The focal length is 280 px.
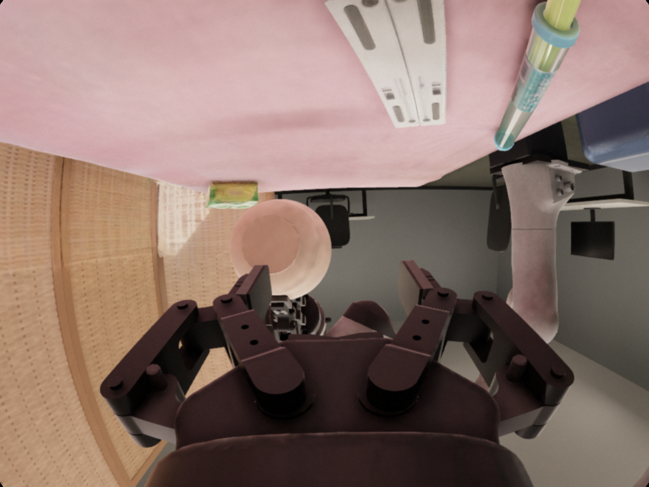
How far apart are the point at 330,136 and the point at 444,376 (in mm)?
366

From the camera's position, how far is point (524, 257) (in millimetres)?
483

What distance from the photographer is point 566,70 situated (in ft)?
0.46

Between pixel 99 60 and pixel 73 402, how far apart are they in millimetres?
798

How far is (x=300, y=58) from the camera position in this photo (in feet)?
0.58

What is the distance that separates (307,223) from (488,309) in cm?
20.0

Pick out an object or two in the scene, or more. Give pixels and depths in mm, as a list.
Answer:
- beige bowl (306,259): 261 mm

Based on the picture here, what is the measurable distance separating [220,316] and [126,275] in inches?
35.84

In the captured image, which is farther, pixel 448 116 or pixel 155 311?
pixel 155 311

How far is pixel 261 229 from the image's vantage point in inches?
10.24

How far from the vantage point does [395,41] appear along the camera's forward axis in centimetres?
13.7

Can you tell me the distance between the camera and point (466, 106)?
25.6cm

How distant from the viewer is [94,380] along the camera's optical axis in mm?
528

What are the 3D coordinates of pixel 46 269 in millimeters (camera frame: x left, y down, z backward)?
(662, 61, -422)

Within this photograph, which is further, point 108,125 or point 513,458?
point 108,125

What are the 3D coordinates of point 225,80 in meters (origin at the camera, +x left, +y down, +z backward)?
(0.084, -0.138, -0.198)

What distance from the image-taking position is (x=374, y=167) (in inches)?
23.62

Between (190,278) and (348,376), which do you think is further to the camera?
(190,278)
